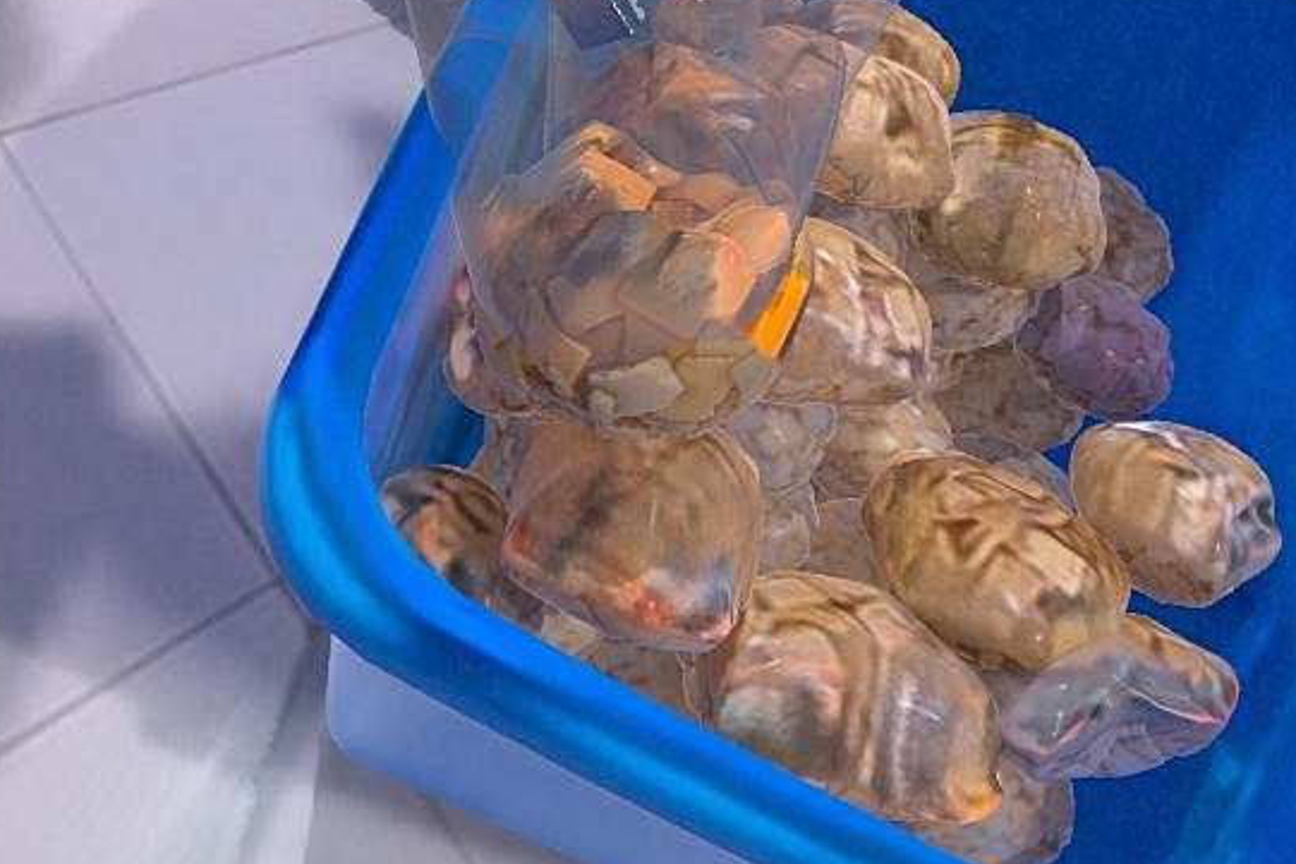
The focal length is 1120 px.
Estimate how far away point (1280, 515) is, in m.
0.67
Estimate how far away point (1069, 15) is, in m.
0.85
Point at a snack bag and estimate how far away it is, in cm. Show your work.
Pixel: (688, 515)
Edge pixels: (510, 515), (761, 547)
Size in pixels = √((761 − 510)² + (547 − 515)²) = 253 px
Actual size ≈ 11.0 cm
Distance from the camera = focal length × actual size ÷ size in pixels = 1120 × 11.0 ÷ 253 = 48.7 cm
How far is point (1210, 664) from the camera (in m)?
0.58
